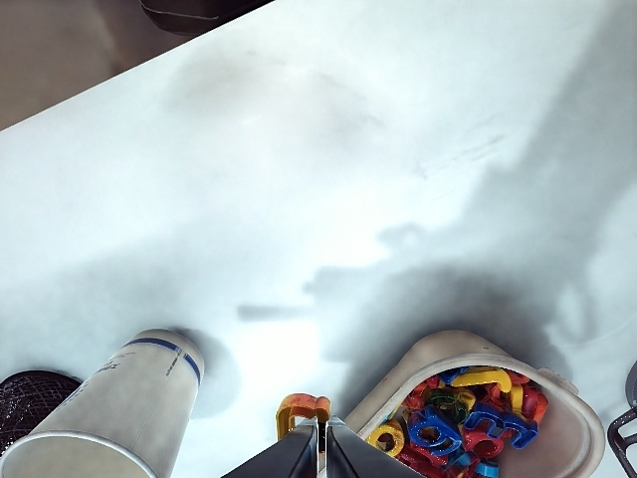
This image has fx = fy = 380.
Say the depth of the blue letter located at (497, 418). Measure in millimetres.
Its depth is about 216 millimetres.
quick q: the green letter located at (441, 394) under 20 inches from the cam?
yes
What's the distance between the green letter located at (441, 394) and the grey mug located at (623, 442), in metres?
Around 0.123 metres.
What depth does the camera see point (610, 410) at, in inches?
About 9.4 inches.
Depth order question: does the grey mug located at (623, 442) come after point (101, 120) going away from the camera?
yes
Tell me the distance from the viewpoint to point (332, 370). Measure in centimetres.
Looks like 24.0 centimetres.
